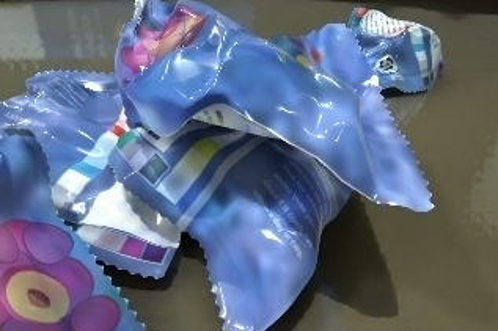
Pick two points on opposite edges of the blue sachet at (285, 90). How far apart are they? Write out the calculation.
Actual span: about 6.3 cm
Edges: (119, 40), (397, 124)
Apparent span = sqrt((397 - 119)^2 + (124 - 40)^2) = 290 px
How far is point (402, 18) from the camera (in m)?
0.35
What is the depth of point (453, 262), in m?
0.10
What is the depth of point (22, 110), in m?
0.10
